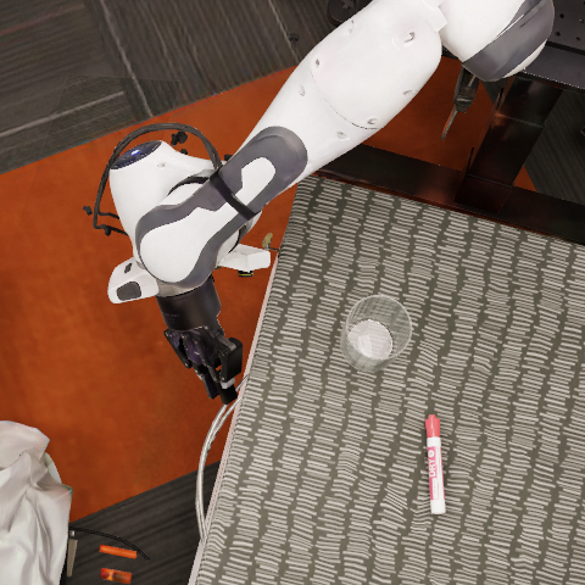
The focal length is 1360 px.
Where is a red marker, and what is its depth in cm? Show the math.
Pixel: (433, 478)
Opposite edges: (433, 437), (438, 514)
Apparent size = √((438 − 433)² + (514 − 437)²) = 77 px
Physical size ≈ 9.4 cm
Depth = focal length × physical size ÷ apparent size = 1360 × 9.4 ÷ 77 = 166.0 cm
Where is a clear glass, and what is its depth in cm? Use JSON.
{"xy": [363, 332], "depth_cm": 173.5}
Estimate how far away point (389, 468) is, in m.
1.694
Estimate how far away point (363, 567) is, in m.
1.659
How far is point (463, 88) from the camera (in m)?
1.708
